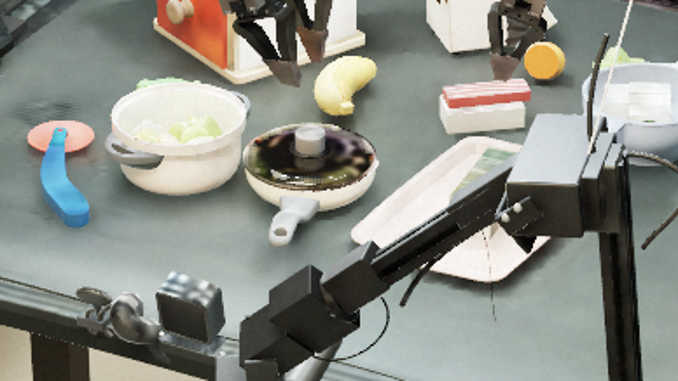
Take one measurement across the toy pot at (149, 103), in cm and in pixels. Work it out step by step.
Real span ≈ 11.5 cm
Endpoints: (111, 124), (240, 150)
Apparent span = √((240 - 111)² + (150 - 124)²) = 132 px
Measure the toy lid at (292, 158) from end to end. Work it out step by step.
Real span ≈ 11.5 cm
Endpoints: (242, 158), (375, 158)
Apparent span = 375 - 242 = 133 px
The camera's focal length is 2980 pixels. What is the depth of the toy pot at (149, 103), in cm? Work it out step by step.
Depth = focal length · real span / apparent span = 2980 · 11.5 / 132 = 259.6 cm
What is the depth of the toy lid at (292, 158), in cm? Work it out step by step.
Depth = focal length · real span / apparent span = 2980 · 11.5 / 133 = 257.7 cm
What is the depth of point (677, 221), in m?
2.59
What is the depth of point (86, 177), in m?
2.63
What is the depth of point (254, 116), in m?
2.74
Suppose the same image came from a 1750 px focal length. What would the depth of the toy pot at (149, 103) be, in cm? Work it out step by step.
Depth = focal length · real span / apparent span = 1750 · 11.5 / 132 = 152.5 cm
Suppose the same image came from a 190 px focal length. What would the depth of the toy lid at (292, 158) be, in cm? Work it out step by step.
Depth = focal length · real span / apparent span = 190 · 11.5 / 133 = 16.4 cm
